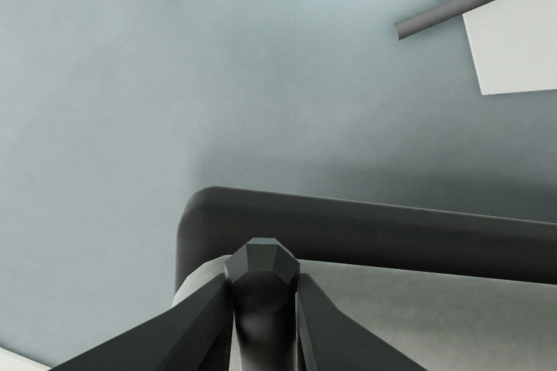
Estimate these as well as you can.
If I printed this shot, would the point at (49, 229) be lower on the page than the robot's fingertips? no
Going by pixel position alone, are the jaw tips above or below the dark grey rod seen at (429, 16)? below
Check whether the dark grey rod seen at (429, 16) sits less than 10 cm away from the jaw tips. no
